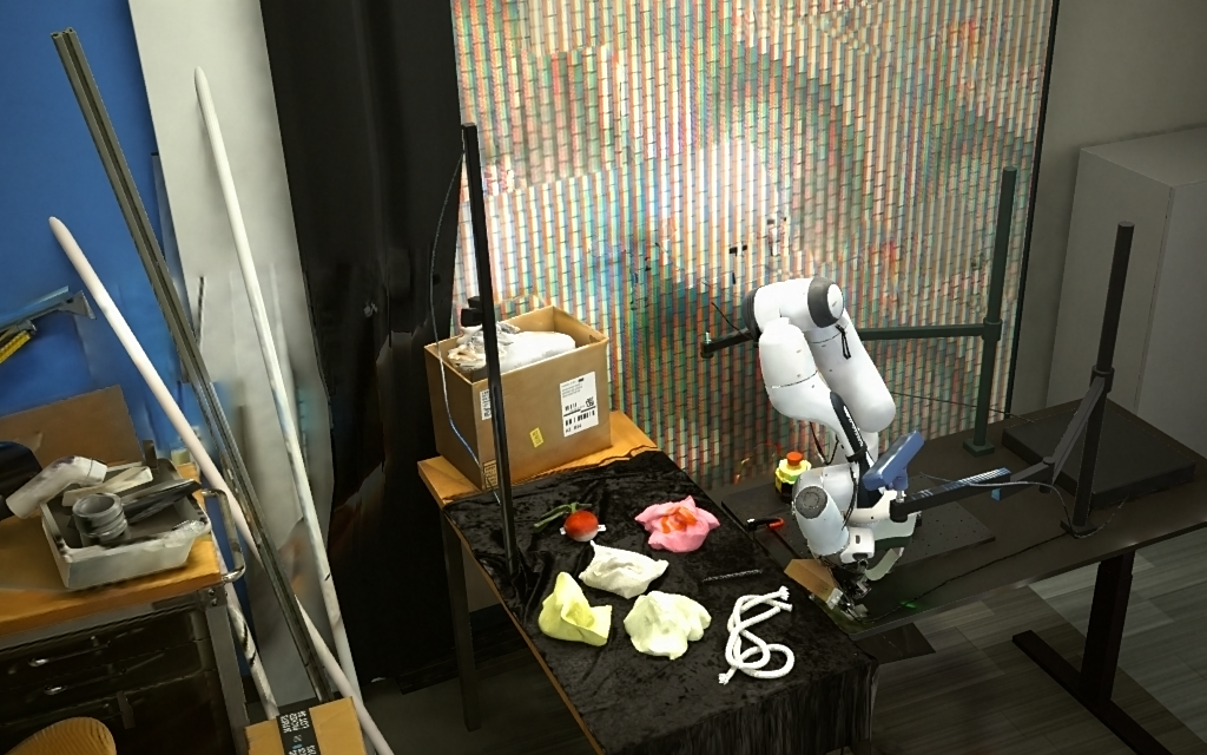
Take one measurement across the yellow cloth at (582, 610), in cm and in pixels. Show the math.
Actual span ~ 14.6 cm
Endpoints: (544, 601), (610, 618)
Span in pixels = sqrt((610 - 544)**2 + (618 - 601)**2) = 68 px
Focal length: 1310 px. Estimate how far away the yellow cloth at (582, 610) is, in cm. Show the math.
Distance = focal length * actual span / span in pixels = 1310 * 14.6 / 68 = 281.3 cm
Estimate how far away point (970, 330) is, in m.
3.26
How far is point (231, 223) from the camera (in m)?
3.13
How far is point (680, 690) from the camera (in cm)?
257.9
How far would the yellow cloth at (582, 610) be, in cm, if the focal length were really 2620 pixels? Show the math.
Distance = focal length * actual span / span in pixels = 2620 * 14.6 / 68 = 562.5 cm
